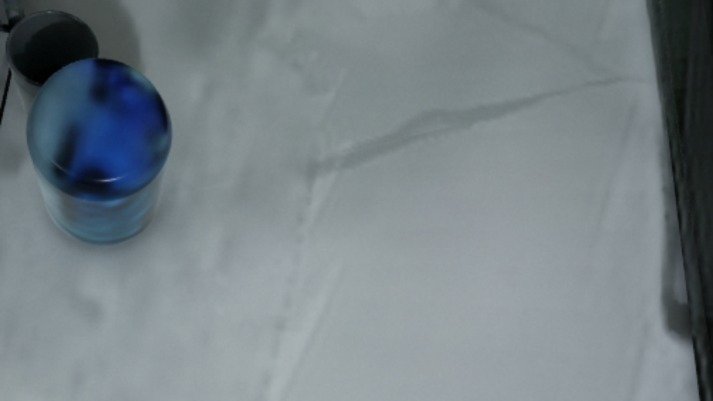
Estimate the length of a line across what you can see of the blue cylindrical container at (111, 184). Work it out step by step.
Real size: about 8.1 cm
Edge pixels: (35, 171), (172, 129)
Size in pixels = sqrt((172 - 35)^2 + (171 - 129)^2) = 143 px
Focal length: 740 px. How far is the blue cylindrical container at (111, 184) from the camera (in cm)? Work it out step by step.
Distance = focal length * real size / size in pixels = 740 * 8.1 / 143 = 41.9 cm
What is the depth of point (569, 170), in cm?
66.5
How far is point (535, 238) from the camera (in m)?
0.636
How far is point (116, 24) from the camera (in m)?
0.581
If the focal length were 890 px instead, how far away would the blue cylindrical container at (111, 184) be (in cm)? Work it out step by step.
Distance = focal length * real size / size in pixels = 890 * 8.1 / 143 = 50.4 cm
